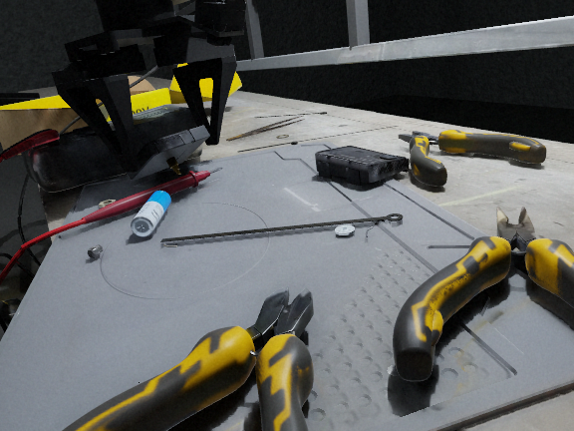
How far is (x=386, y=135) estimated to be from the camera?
47.8cm

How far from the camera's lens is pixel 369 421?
0.462 ft

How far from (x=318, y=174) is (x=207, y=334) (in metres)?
0.234

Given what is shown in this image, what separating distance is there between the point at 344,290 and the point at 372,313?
0.022 meters

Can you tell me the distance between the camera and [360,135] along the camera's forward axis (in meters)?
0.492

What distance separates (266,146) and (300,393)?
37.8cm

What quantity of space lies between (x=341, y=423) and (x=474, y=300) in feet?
0.263

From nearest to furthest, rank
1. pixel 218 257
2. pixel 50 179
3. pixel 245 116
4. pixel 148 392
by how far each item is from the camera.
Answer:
pixel 148 392
pixel 218 257
pixel 50 179
pixel 245 116

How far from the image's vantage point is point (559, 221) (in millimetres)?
248

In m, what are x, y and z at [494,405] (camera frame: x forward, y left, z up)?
(0.137, -0.062, -0.056)

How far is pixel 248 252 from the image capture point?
260 mm

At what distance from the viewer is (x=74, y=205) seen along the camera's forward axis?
37.7cm

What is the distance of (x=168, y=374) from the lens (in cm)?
14.5

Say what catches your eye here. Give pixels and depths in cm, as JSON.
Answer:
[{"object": "yellow black diagonal cutters", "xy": [185, 397], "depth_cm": 14.3}, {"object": "small yellow black pliers", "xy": [522, 148], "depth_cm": 33.4}, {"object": "blue white aa battery", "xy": [147, 213], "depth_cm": 29.8}, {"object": "red test probe", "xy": [116, 207], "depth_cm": 33.5}, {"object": "black clock movement", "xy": [343, 159], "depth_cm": 34.2}]

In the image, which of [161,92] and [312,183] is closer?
[312,183]

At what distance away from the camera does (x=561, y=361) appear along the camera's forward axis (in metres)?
0.151

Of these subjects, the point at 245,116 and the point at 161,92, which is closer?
the point at 161,92

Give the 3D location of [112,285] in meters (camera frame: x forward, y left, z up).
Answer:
(0.245, 0.087, -0.035)
